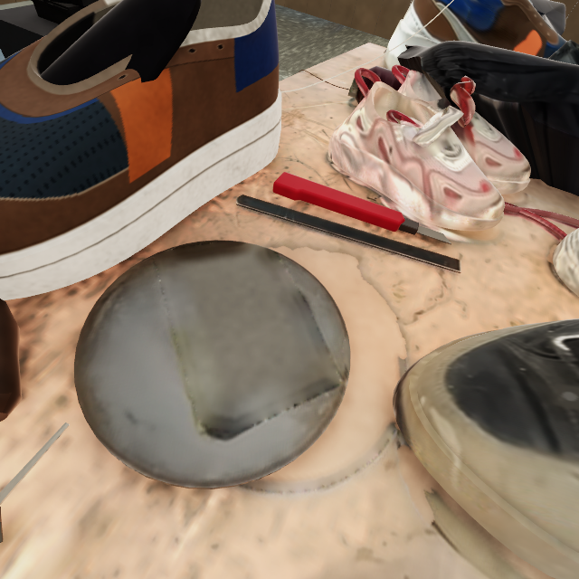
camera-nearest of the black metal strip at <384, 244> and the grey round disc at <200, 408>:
grey round disc
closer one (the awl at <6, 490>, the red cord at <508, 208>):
awl
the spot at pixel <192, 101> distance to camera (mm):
183
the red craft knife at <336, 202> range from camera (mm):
246
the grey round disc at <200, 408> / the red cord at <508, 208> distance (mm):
301
